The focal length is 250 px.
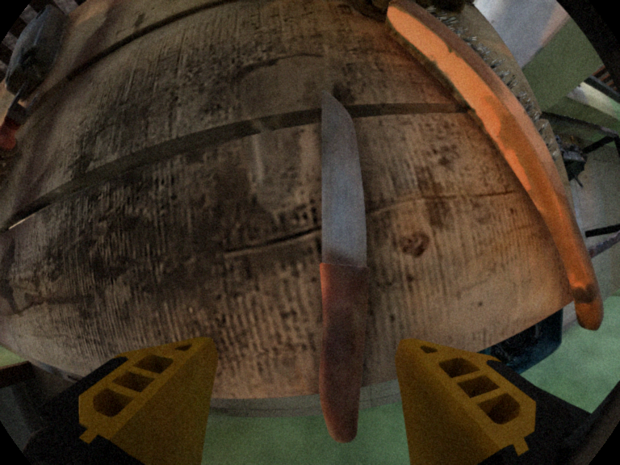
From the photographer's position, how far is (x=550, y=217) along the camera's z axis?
0.10 m

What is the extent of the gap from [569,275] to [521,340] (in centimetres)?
78.2

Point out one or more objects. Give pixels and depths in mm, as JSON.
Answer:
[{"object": "wooden wire brush", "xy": [506, 128], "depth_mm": 97}, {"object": "brown handled knife", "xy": [346, 340], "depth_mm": 100}]

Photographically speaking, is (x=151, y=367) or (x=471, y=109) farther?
(x=471, y=109)

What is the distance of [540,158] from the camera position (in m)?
0.09

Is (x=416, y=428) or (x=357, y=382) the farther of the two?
(x=357, y=382)

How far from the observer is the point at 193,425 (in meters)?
0.06

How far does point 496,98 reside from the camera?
0.09 meters

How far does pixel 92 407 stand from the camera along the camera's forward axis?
0.03 metres

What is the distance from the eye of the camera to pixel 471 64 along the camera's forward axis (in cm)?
9.1

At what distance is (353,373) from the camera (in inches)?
3.90

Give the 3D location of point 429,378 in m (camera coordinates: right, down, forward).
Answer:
(0.036, 0.044, 0.061)

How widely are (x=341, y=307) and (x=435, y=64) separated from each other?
0.14m

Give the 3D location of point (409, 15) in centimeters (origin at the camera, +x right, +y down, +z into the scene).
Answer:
(5.7, -12.5, 9.7)

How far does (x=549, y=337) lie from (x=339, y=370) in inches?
40.95

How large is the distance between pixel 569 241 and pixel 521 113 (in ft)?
0.26

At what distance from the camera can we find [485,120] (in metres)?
0.11

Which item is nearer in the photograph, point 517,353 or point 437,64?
point 437,64
